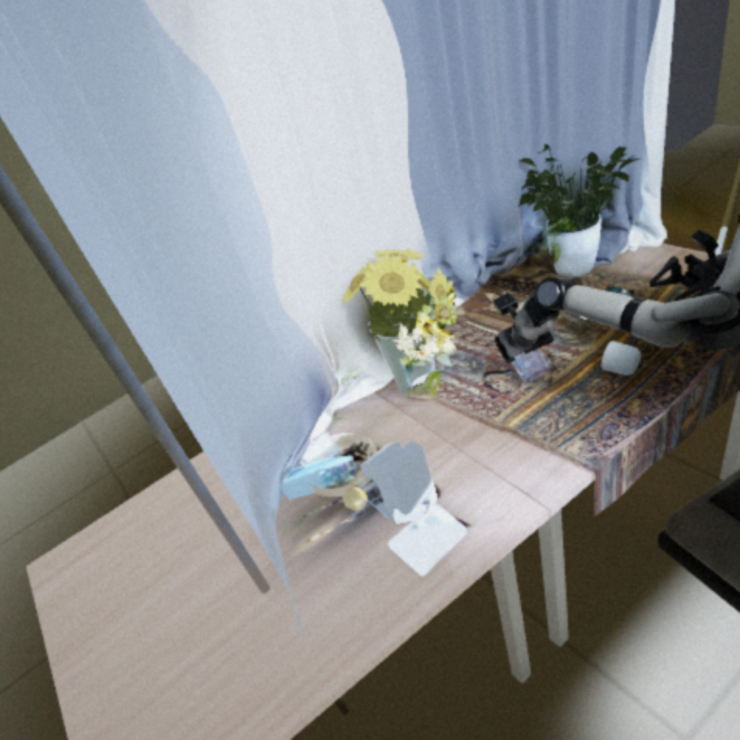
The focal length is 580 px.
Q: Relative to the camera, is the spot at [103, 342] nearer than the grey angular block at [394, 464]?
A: yes
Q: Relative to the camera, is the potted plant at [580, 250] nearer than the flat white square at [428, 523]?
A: no
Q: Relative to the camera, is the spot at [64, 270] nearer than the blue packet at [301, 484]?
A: yes
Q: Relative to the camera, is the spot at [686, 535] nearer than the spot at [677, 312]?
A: no
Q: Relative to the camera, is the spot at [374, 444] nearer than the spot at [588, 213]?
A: yes
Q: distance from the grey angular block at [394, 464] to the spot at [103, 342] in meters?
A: 0.59 m
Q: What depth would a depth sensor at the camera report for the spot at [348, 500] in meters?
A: 1.25 m
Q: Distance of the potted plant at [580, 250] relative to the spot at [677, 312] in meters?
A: 0.76 m
